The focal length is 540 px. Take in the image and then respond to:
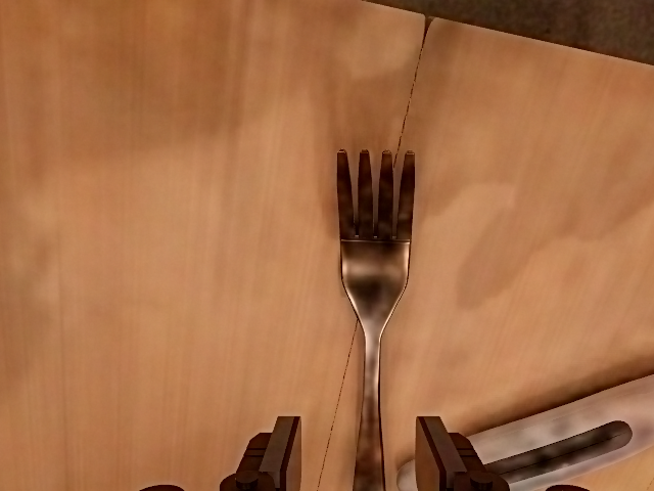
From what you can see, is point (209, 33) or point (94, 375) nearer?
point (209, 33)

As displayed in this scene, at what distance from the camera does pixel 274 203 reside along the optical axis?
7.65 inches

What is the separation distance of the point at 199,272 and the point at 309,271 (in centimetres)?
4.2

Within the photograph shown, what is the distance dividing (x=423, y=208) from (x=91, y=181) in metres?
0.119

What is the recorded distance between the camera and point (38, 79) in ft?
0.590

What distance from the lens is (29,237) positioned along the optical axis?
0.670ft

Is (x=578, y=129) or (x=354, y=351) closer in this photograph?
(x=578, y=129)

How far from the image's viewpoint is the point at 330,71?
174 mm

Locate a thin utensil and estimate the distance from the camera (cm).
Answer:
(368,259), 19.8 cm

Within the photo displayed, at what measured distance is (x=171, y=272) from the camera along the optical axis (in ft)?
0.682

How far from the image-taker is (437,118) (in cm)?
17.9

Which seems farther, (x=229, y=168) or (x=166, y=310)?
(x=166, y=310)

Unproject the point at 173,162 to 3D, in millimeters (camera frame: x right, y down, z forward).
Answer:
(-54, -29, 190)

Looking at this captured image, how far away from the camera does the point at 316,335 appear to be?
217 millimetres

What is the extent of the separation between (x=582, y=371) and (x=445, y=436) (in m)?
0.104

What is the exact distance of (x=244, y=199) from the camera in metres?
0.194

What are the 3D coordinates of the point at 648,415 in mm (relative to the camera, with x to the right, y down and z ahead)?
(125, 66, 205)

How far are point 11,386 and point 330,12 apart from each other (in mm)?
201
